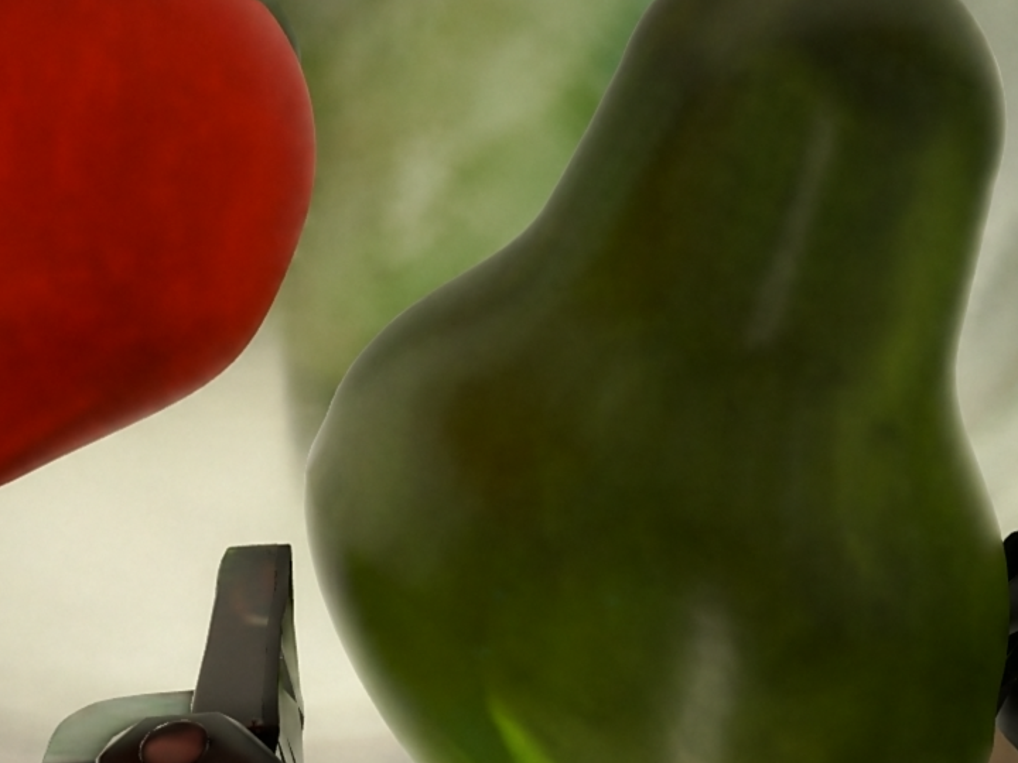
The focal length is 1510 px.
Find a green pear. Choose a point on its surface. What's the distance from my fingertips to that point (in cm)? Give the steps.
Where the fingertips would meet: at (623, 578), depth ~ 16.8 cm
Green pear: at (634, 541), depth ~ 13.0 cm
Ahead = object depth - fingertip depth = 13.0 - 16.8 = -3.8 cm
Right of the fingertips ~ -0.5 cm
Down from the fingertips ~ -1.1 cm
Straight-line distance = sqrt(ahead**2 + right**2 + down**2) = sqrt((-3.8)**2 + (-0.5)**2 + (-1.1)**2) = 4.0 cm
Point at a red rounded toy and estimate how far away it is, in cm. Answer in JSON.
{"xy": [72, 238], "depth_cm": 10.6}
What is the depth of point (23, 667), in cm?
19.9
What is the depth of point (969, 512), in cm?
13.7
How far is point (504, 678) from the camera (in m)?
0.14
